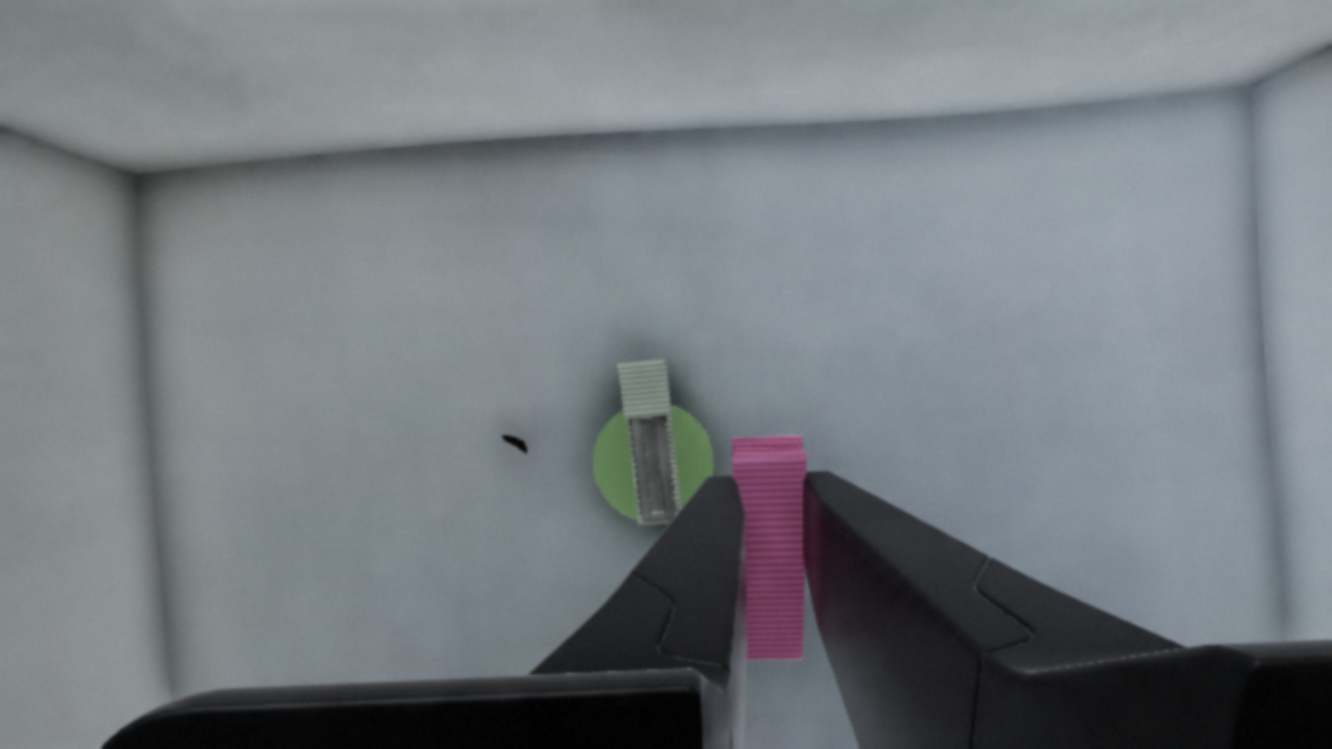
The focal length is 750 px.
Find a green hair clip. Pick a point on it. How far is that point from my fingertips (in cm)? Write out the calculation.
Where the fingertips would meet: pixel (759, 509), depth ≈ 10.8 cm
Green hair clip: pixel (666, 449), depth ≈ 15.3 cm
Ahead = object depth - fingertip depth = 15.3 - 10.8 = 4.5 cm
Right of the fingertips ≈ -1.3 cm
Down from the fingertips ≈ -0.4 cm
Distance = √(ahead² + right² + down²) = √(4.5² + (-1.3)² + (-0.4)²) = 4.7 cm
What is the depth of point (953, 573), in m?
0.070
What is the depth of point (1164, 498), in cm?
15.4
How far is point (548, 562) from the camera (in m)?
0.165
